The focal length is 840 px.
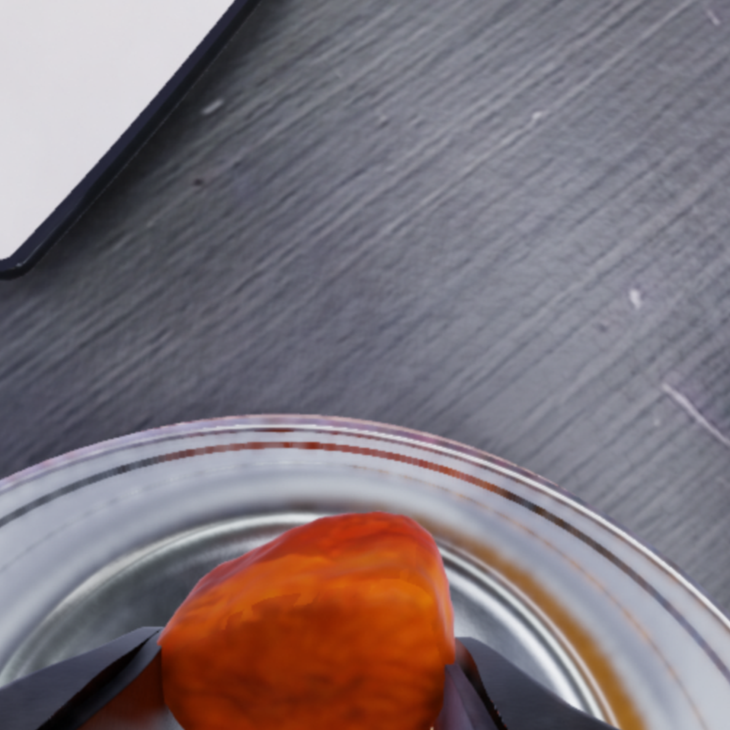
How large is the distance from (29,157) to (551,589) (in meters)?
0.12

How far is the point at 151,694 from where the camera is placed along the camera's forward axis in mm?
85

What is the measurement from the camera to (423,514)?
145 mm

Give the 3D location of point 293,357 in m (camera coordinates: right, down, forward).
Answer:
(-0.014, -0.002, 0.160)

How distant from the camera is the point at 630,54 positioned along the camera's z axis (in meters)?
0.17

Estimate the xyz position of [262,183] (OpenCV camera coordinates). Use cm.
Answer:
(-2.0, -3.6, 16.6)

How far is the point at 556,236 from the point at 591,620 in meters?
0.07

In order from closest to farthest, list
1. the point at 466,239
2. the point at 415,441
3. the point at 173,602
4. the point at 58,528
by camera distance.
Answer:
the point at 415,441 → the point at 58,528 → the point at 173,602 → the point at 466,239

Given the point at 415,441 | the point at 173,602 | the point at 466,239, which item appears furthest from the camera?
the point at 466,239

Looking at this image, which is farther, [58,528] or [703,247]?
[703,247]

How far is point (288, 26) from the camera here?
0.564 ft

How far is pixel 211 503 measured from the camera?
0.475 feet

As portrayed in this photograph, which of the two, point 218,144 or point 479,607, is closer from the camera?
point 479,607

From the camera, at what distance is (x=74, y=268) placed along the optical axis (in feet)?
0.53

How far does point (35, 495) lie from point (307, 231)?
83 millimetres

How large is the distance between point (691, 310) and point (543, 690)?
11.0 cm

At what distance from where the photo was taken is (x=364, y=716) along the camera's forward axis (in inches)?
3.61

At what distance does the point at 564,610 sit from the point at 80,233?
114 mm

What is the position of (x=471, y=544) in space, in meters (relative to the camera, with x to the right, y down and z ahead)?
(0.019, 0.031, 0.146)

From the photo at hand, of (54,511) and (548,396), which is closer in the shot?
(54,511)

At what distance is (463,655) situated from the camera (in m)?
0.10

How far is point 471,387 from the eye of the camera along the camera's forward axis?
6.30 inches

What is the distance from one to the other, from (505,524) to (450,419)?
0.110 ft
